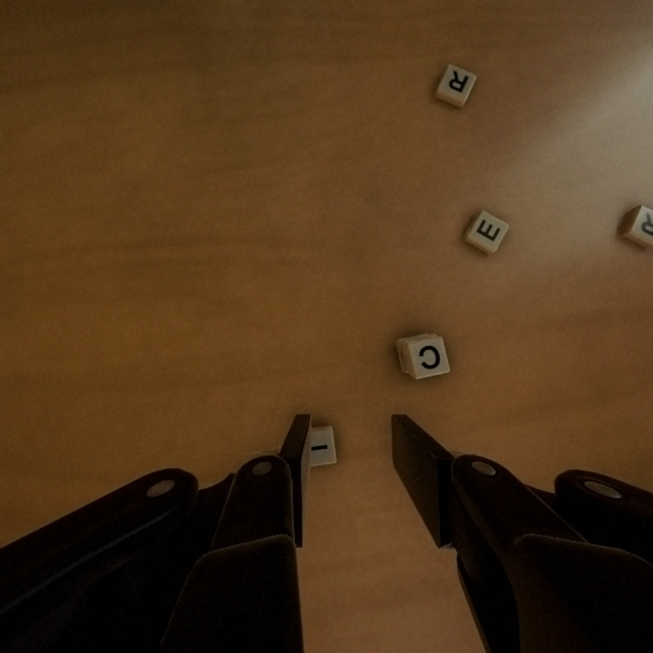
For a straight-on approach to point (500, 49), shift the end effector 3.8 inches to the right and 8.8 inches up.
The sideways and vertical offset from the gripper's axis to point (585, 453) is 5.3 inches to the right and 0.8 inches down.
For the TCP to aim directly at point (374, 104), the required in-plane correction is 0.7 inches to the right and 7.3 inches up.
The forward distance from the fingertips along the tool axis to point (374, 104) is 0.8 inches.
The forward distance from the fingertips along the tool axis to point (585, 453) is 1.0 inches.
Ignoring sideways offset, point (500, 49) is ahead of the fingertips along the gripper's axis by 0.8 inches.
